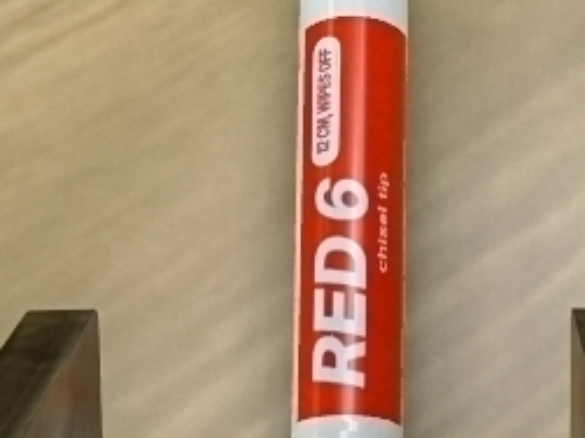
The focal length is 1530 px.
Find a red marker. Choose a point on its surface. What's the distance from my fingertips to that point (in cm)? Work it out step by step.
Where the fingertips would meet: pixel (336, 384), depth ~ 16.8 cm
Red marker: pixel (353, 408), depth ~ 21.6 cm
Forward = object depth - fingertip depth = 21.6 - 16.8 = 4.8 cm
Right of the fingertips ~ 0.0 cm
Down from the fingertips ~ 1.4 cm
Straight-line distance = sqrt(forward**2 + right**2 + down**2) = sqrt(4.8**2 + 0.0**2 + 1.4**2) = 5.0 cm
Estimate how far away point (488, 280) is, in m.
0.24
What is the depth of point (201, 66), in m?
0.26
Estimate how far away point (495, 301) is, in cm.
24.1
